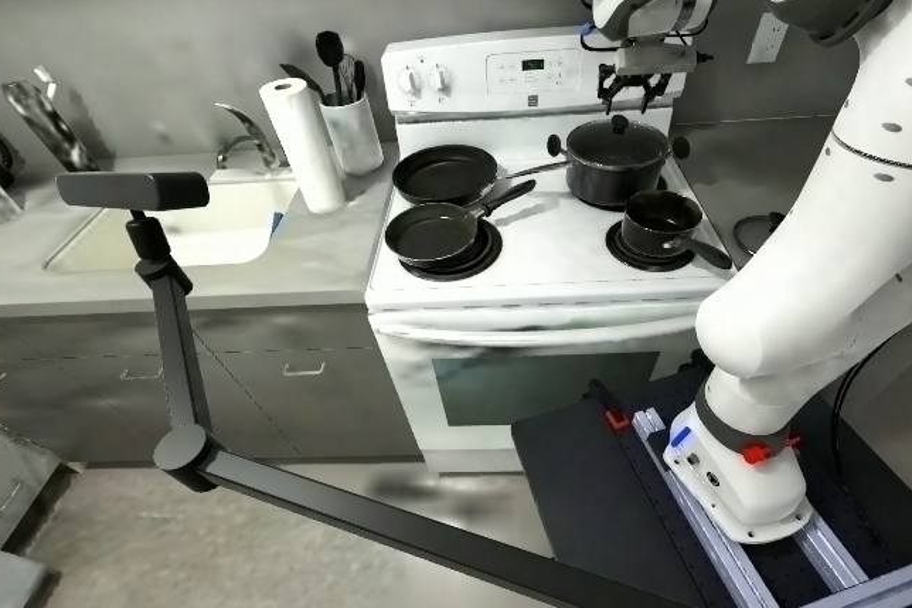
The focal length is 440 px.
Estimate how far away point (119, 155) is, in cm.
137.9
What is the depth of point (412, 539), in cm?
25.4
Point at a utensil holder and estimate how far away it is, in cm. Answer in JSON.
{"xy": [351, 121], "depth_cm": 111.3}
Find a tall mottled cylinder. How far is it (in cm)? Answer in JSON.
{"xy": [21, 94], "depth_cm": 108.4}
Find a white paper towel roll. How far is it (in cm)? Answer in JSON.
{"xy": [313, 148], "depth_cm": 98.2}
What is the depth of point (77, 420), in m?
1.35
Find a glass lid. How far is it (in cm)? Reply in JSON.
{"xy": [618, 133], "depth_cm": 98.7}
